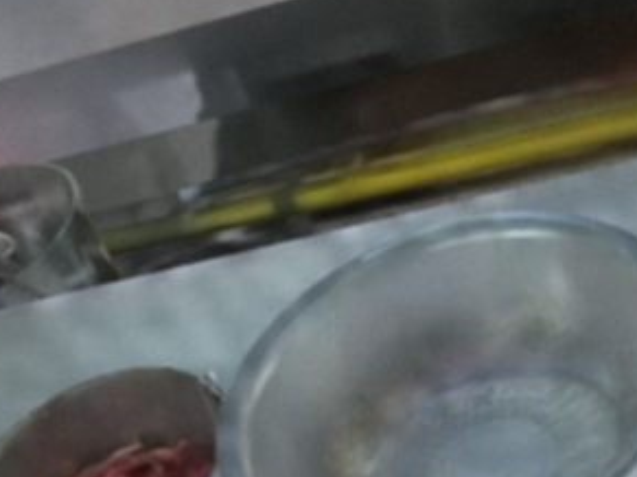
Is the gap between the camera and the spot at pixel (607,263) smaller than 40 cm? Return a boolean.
False
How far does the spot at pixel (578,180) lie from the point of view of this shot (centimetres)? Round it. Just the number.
99
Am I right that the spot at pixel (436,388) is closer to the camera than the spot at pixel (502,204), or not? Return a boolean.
True
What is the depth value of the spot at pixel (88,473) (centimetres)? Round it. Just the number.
87
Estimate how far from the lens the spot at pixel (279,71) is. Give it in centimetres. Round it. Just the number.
229
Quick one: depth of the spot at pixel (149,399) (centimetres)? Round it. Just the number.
88
